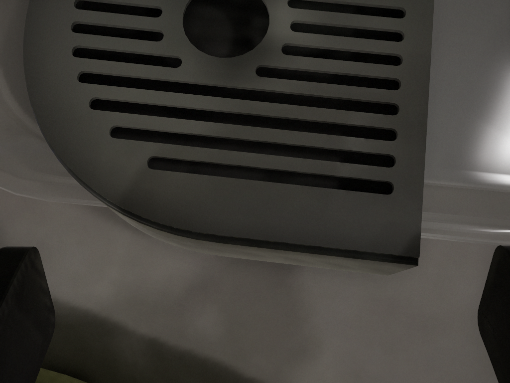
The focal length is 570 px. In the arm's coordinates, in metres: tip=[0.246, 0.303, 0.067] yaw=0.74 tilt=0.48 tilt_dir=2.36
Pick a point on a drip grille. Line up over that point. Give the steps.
Drip grille: pixel (74, 125)
Going straight down, the gripper lands at: (266, 240)
Gap right in the picture ≈ -0.044 m
Gap up in the picture ≈ 0.026 m
Picture right, in the arm's axes = (cos(yaw), sin(yaw)) = (cos(0.74), sin(0.74)) = (0.738, 0.674)
Picture up, in the arm's axes = (-sin(yaw), cos(yaw)) = (-0.674, 0.738)
Move = gap right × picture right + gap up × picture up = -0.044 × (0.738, 0.674) + 0.026 × (-0.674, 0.738) = (-0.050, -0.010) m
Target = tip + move = (0.246, 0.303) + (-0.050, -0.010) = (0.196, 0.293) m
Distance to move = √((-0.050)² + (-0.010)²) = 0.051 m
Lined up already (within 0.02 m)? 0.051 ≥ 0.02, so no
